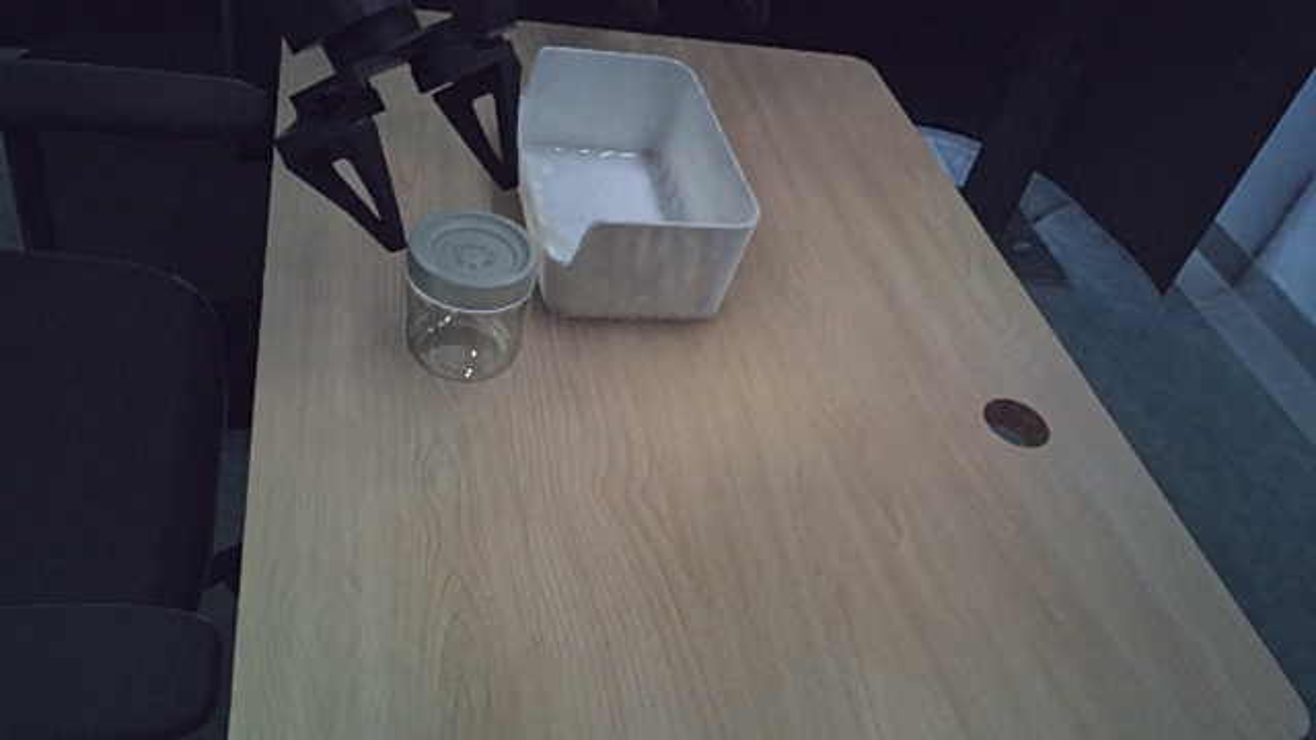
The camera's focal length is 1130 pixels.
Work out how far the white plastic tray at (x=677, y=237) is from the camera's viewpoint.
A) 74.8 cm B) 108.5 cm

A) 74.8 cm

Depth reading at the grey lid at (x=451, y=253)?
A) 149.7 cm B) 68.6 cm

B) 68.6 cm

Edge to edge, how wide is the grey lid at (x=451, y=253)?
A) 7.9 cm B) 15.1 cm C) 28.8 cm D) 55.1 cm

A) 7.9 cm

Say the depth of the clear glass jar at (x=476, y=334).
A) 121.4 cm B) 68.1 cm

B) 68.1 cm

